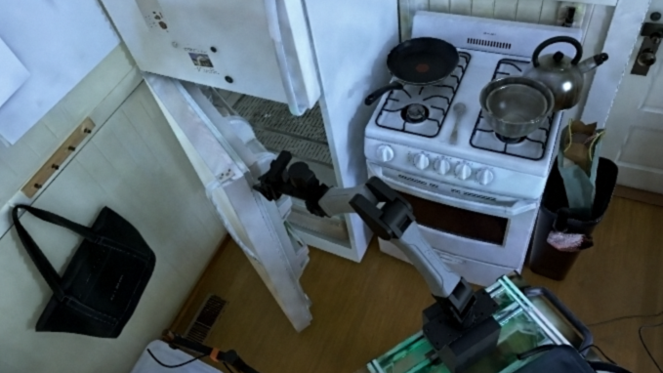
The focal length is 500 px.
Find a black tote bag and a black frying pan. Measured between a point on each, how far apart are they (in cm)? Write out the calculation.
Black tote bag: pixel (122, 259), depth ≈ 186.6 cm
Black frying pan: pixel (442, 61), depth ≈ 187.7 cm
Offset in the image plane ≈ 141.3 cm
Depth offset = 187.7 − 186.6 = 1.1 cm
Straight-line distance = √(offset in the image plane² + depth offset²) = √(141.3² + 1.1²) = 141.3 cm
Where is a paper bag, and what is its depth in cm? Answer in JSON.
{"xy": [586, 147], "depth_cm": 176.8}
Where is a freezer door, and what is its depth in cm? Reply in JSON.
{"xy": [262, 45], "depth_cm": 140.9}
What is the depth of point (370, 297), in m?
2.35
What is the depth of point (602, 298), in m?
2.15
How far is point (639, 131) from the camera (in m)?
2.19
